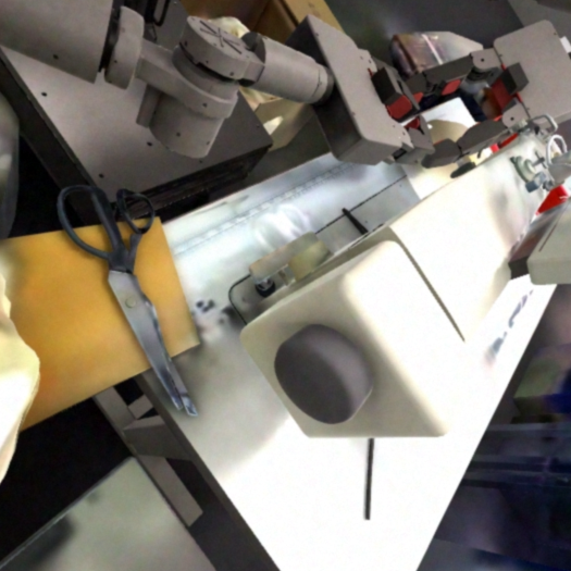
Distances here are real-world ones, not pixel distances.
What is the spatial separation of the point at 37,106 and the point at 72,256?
59.7cm

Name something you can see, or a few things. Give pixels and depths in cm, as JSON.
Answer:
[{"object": "large scissors", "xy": [134, 313], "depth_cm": 39.7}, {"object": "dark grey knob", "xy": [306, 374], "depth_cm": 27.2}]

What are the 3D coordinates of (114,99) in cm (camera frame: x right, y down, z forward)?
(-38.3, -41.5, 87.7)

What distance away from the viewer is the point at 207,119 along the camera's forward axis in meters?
0.375

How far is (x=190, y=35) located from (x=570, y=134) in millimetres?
1352

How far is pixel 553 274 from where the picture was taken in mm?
352

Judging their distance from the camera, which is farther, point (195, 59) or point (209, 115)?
point (209, 115)

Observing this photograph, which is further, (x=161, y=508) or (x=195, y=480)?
(x=195, y=480)

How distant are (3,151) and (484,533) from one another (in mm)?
2103

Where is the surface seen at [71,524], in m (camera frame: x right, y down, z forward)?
(-0.205, 0.230, 0.361)

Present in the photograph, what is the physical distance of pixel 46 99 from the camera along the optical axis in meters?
0.792

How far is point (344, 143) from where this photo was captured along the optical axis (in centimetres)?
47.1

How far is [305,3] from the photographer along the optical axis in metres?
1.522

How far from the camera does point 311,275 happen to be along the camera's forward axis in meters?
0.399

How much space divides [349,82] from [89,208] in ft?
2.093

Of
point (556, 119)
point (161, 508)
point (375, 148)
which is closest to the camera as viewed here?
point (161, 508)

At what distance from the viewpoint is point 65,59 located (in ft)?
1.016

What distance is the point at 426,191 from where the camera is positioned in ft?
2.583
